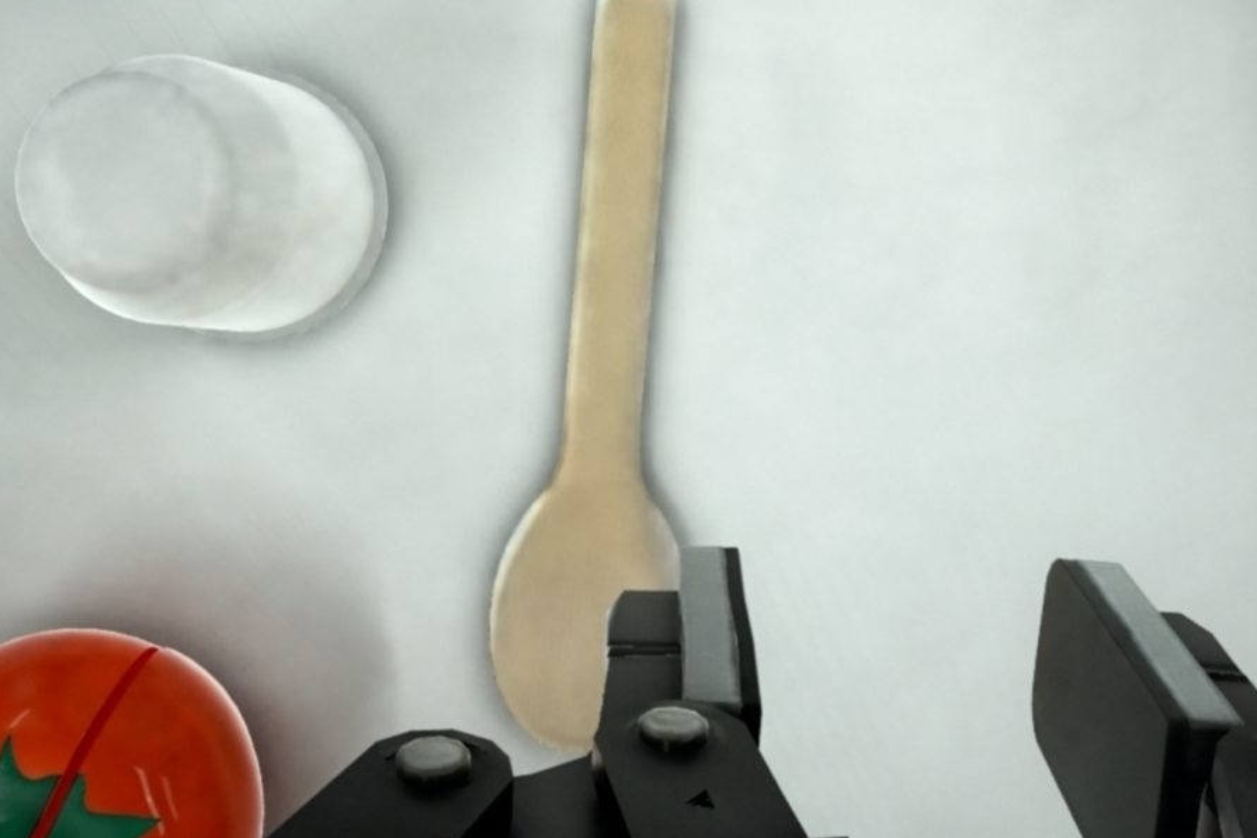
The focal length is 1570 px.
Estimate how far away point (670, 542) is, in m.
0.267
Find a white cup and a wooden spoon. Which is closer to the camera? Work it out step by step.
White cup: at (235, 193), depth ≈ 20.2 cm
Wooden spoon: at (558, 673), depth ≈ 26.8 cm
Comparison: 20.2 < 26.8
Closer: white cup
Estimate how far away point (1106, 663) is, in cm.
14.5
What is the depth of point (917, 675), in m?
0.271
